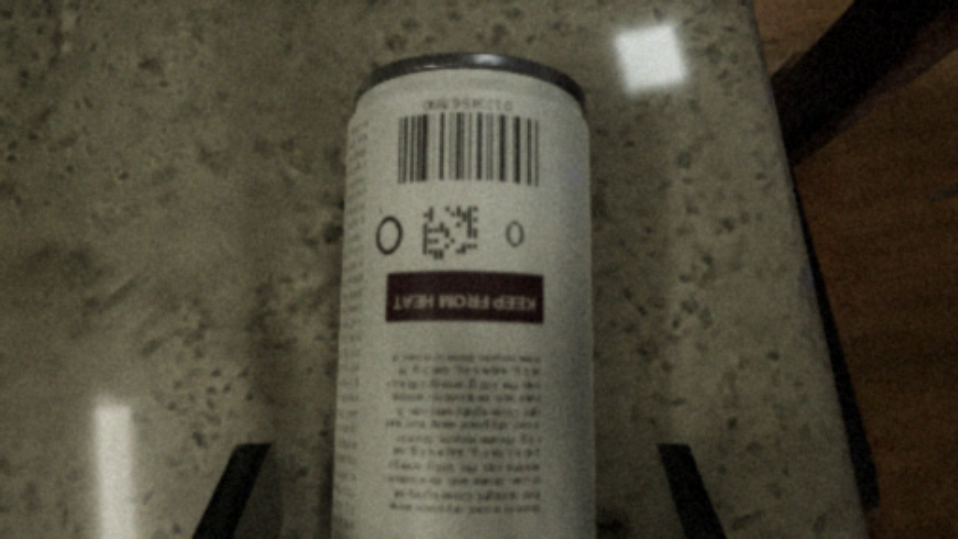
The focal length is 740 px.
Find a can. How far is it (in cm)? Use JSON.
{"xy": [416, 347], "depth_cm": 13.3}
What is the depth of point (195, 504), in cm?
17.9
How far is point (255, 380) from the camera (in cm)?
18.4
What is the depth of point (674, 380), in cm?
18.4
